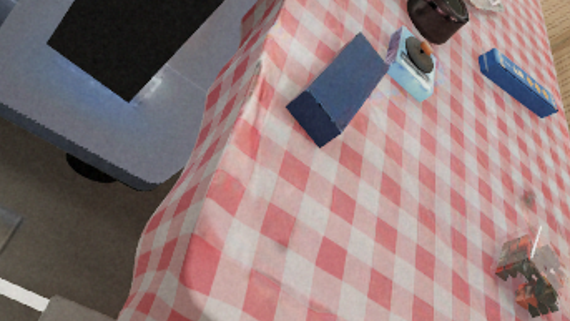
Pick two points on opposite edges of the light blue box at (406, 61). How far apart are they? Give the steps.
Physical span ≈ 8.8 cm
Endpoints: (389, 43), (433, 88)
Span in the image = √((433 − 389)² + (88 − 43)²) = 63 px
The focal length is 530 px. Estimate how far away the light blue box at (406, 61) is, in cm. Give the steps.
Depth = focal length × physical span / span in the image = 530 × 8.8 / 63 = 74.0 cm
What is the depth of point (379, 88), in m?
0.68
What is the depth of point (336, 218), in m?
0.52
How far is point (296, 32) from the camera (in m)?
0.61
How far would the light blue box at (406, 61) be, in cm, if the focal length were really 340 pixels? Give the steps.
Depth = focal length × physical span / span in the image = 340 × 8.8 / 63 = 47.5 cm
